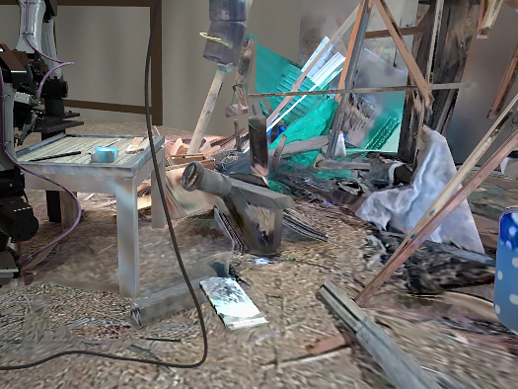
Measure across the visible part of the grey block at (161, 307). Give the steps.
Physical span: about 6.2 cm
Edges: (156, 292), (165, 316)
Span in the image = sqrt((165 - 156)^2 + (316 - 292)^2) = 26 px
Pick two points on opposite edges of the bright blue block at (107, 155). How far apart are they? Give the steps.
Physical span: about 6.8 cm
Edges: (90, 155), (118, 155)
Span in the image = 118 - 90 = 28 px
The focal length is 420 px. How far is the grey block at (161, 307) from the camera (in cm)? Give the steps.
Depth = focal length * physical span / span in the image = 420 * 6.2 / 26 = 100.2 cm
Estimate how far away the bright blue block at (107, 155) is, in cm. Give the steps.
Depth = focal length * physical span / span in the image = 420 * 6.8 / 28 = 102.0 cm
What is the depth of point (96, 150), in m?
1.049
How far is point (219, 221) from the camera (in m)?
1.382
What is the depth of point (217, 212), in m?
1.382
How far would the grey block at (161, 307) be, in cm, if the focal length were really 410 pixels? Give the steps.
Depth = focal length * physical span / span in the image = 410 * 6.2 / 26 = 97.8 cm
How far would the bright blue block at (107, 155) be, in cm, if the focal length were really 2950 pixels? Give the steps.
Depth = focal length * physical span / span in the image = 2950 * 6.8 / 28 = 716.4 cm
